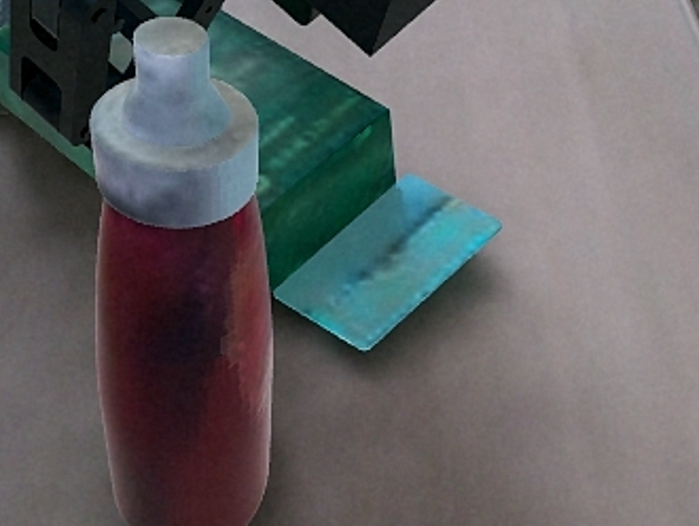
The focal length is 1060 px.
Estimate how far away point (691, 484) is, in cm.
37.7
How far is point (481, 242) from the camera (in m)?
0.42
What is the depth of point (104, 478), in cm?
35.2
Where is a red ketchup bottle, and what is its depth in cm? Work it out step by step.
Location: (166, 457)
Endpoints: (97, 376), (273, 369)
Apparent span = √((273 - 97)² + (376 - 369)²) = 176 px
True span ≈ 4.9 cm
Distance from the camera = focal length × true span / apparent span = 1060 × 4.9 / 176 = 29.5 cm
